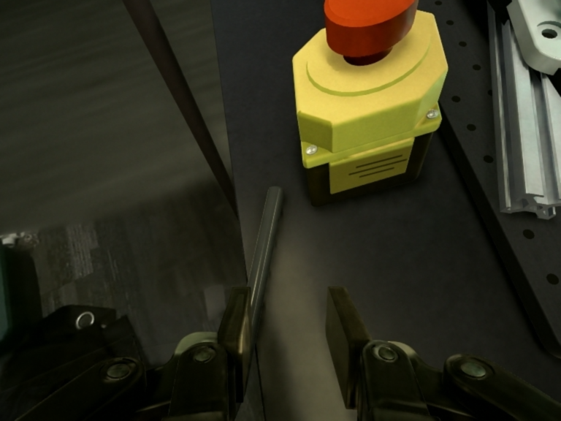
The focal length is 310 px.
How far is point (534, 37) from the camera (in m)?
0.184
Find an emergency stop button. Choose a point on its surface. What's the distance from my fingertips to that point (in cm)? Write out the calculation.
Where the fingertips would meet: at (289, 307), depth ≈ 12.5 cm
Emergency stop button: at (372, 110), depth ≈ 15.1 cm
Ahead = object depth - fingertip depth = 15.1 - 12.5 = 2.6 cm
Right of the fingertips ≈ 4.1 cm
Down from the fingertips ≈ -8.7 cm
Distance = √(ahead² + right² + down²) = √(2.6² + 4.1² + (-8.7)²) = 10.0 cm
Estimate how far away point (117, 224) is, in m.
1.153
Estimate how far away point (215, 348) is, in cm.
8.0
